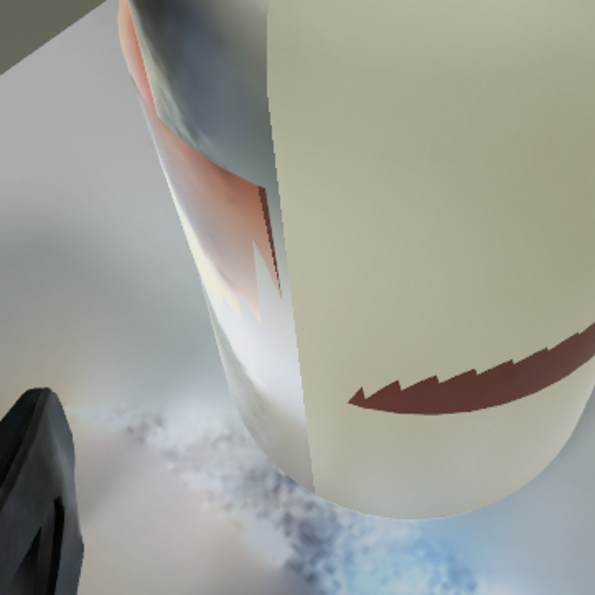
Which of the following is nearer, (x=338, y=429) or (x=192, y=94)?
(x=192, y=94)

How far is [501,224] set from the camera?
0.281ft

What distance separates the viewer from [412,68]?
7.0cm

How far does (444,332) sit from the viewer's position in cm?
10.3

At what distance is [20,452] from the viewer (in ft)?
0.333

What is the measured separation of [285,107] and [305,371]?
0.166 feet

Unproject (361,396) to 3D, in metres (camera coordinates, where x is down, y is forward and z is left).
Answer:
(0.013, 0.120, -0.008)

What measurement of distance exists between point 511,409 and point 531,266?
3.7 centimetres

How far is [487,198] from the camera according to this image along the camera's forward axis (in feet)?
0.269

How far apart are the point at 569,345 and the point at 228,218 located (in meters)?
0.046

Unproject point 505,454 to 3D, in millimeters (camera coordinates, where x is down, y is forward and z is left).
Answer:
(23, 139, -31)

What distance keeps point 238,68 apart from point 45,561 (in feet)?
0.218

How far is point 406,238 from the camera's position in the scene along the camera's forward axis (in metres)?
0.088

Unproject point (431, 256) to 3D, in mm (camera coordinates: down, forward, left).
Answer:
(-4, 90, -13)

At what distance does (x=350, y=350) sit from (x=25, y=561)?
4.4 cm

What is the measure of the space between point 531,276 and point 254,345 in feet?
0.144

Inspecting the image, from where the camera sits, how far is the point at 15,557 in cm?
9.8

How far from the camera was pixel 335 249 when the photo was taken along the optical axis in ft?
0.305

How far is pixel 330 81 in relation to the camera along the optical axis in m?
0.073
